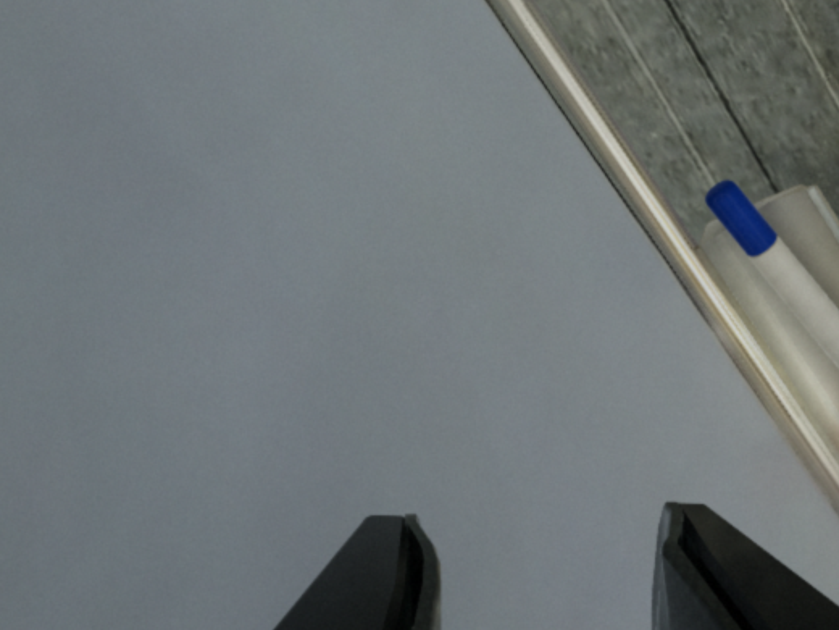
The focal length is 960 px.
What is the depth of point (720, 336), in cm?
29.4
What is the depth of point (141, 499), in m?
0.139
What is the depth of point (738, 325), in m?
0.298
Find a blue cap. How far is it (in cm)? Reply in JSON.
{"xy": [739, 220], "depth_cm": 28.4}
